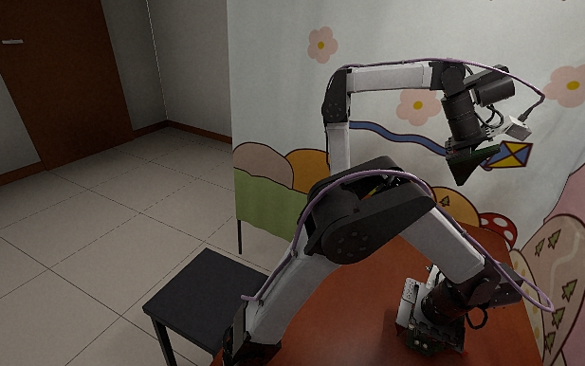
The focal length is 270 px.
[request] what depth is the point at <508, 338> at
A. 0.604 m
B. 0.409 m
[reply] A
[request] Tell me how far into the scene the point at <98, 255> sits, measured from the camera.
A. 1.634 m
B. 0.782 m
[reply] A
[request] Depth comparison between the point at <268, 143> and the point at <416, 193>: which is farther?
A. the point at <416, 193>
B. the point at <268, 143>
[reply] B
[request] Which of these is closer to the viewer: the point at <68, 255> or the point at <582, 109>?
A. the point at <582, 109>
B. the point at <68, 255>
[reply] A
